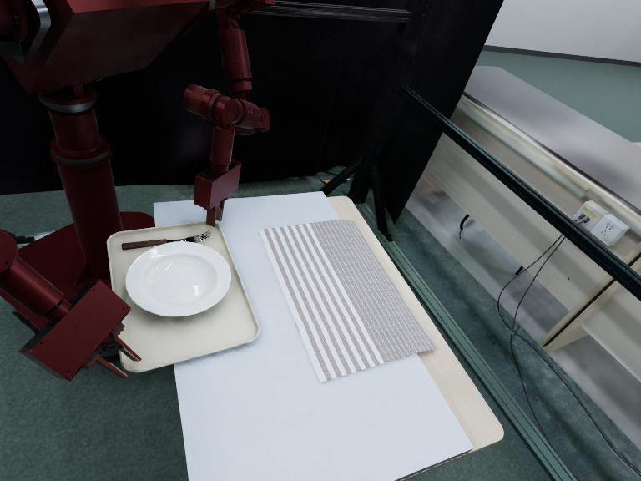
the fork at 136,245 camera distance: 36.1 inches
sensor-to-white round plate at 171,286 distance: 33.6 inches
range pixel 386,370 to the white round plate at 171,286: 19.4 inches
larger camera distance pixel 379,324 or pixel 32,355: pixel 379,324
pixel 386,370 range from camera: 32.4 inches
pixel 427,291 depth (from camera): 75.4 inches
